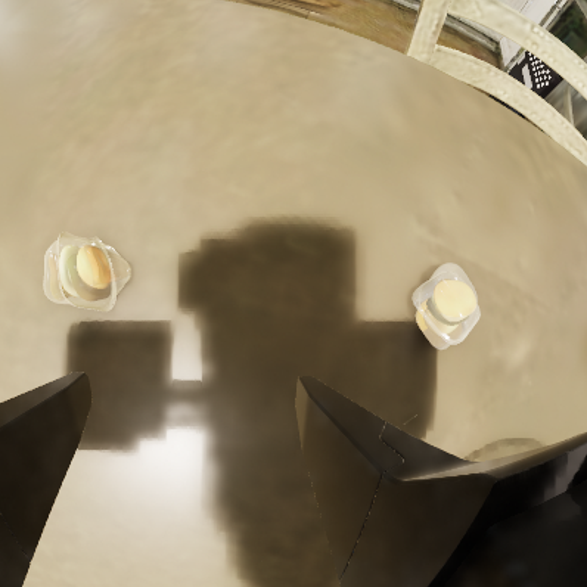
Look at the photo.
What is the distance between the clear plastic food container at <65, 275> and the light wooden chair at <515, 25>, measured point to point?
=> Estimated: 56.8cm.
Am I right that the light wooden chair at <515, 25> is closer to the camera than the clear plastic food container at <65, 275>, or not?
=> Nope
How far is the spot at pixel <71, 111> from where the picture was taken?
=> 19.3cm from the camera.
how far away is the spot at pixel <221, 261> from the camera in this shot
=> I'd say 19.0cm.
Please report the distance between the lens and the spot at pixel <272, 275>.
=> It's roughly 19.4cm from the lens.
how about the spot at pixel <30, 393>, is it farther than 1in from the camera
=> Yep
